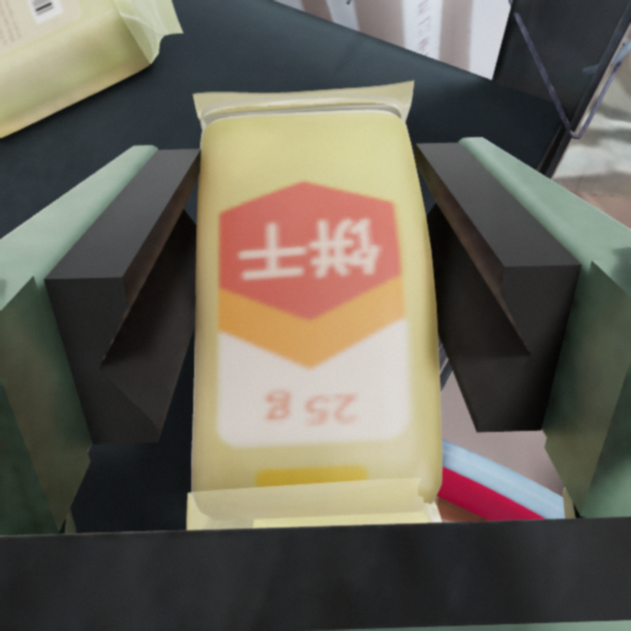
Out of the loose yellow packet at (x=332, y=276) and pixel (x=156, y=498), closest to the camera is the loose yellow packet at (x=332, y=276).
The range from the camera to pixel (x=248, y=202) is 0.09m.
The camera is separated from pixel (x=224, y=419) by 0.08m.
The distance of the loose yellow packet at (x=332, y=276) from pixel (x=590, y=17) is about 0.11m.
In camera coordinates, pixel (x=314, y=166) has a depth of 0.09m.
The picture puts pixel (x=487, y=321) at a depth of 0.07m.
